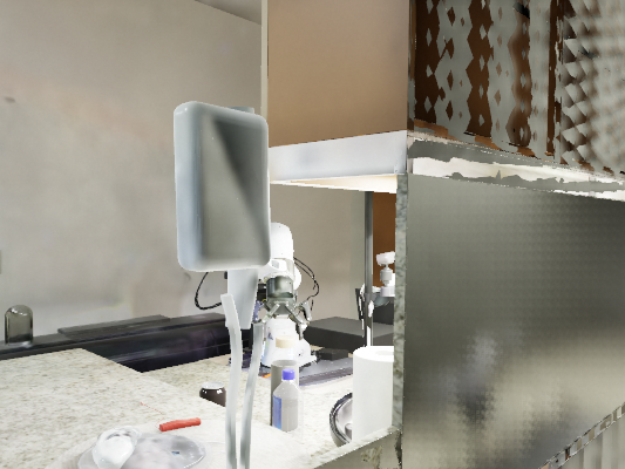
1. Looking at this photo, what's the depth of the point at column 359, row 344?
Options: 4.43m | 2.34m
2.34m
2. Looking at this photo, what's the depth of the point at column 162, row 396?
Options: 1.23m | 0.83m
1.23m
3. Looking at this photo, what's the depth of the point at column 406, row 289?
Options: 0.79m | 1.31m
0.79m
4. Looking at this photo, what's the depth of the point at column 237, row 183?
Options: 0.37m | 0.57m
0.57m
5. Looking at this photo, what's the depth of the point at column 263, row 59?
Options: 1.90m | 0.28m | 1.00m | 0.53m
1.00m
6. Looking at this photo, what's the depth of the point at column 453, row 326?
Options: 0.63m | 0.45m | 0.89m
0.89m
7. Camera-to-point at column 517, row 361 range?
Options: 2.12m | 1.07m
1.07m
